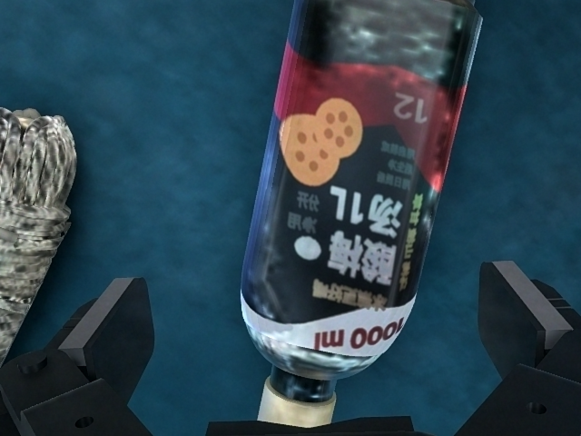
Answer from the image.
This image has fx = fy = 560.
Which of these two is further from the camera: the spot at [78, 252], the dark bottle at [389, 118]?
The spot at [78, 252]
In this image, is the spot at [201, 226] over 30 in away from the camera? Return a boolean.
False
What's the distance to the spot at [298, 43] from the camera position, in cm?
About 18.9 cm
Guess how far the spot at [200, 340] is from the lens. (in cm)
About 26.8 cm
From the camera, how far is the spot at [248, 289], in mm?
About 204 mm
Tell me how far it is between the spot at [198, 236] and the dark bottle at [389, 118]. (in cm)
About 11.4 cm
